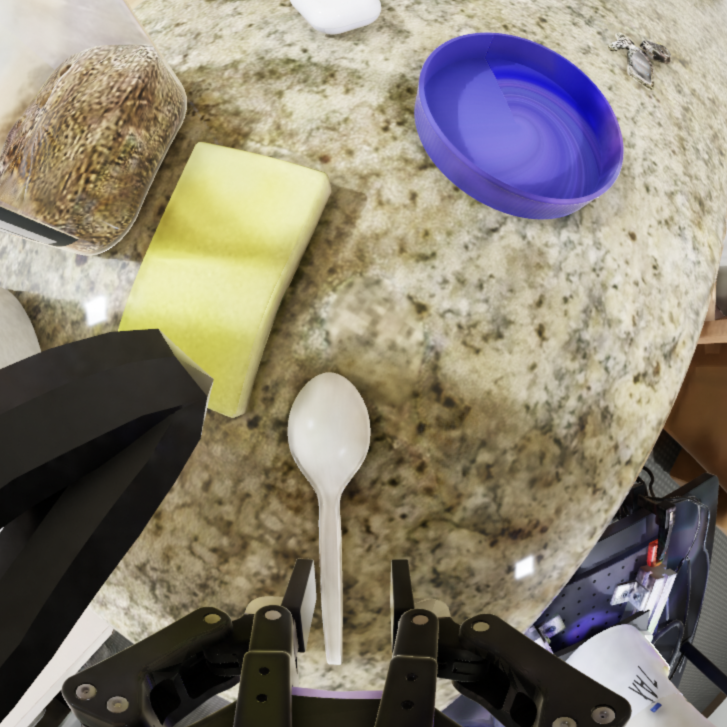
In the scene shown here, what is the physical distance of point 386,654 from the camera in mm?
168

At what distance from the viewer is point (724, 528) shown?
2.268 feet

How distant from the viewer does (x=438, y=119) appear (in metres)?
0.16

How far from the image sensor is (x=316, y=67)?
16.6 cm

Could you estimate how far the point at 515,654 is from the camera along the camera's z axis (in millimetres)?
72

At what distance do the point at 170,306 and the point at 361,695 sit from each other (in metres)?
0.16

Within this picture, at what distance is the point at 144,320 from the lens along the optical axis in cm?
14.9

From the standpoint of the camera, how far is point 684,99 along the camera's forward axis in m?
0.17

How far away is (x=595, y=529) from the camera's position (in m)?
0.17

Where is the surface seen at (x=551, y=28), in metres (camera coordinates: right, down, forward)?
(0.131, -0.238, 0.165)

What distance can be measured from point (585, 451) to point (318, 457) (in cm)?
13.5

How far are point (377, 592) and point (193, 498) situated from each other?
0.11 metres

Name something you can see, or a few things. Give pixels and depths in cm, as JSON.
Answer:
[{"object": "yellow green sponge", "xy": [217, 279], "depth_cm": 15.0}, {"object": "white spoon", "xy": [321, 439], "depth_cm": 15.5}]

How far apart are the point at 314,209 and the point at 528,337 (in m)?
0.11

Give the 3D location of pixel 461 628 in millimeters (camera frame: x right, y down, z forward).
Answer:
(28, 78, 88)
